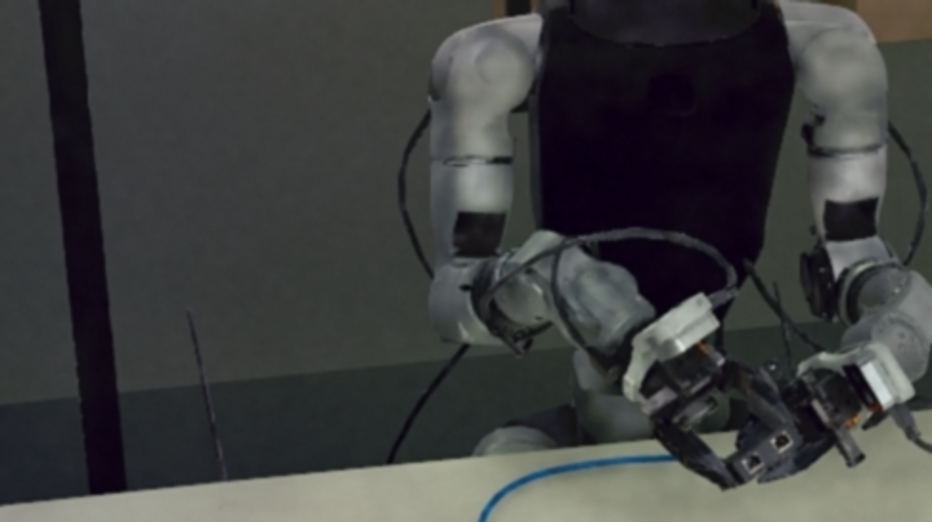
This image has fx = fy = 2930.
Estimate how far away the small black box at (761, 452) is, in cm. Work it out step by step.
Actual size ≈ 5.9 cm
Endpoints: (731, 474), (795, 428)
Size in pixels = √((795 − 731)² + (474 − 428)²) = 79 px
Distance from the camera = focal length × actual size / size in pixels = 2930 × 5.9 / 79 = 218.8 cm
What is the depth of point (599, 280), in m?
2.17
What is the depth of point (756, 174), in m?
2.38
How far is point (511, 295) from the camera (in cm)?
220.2
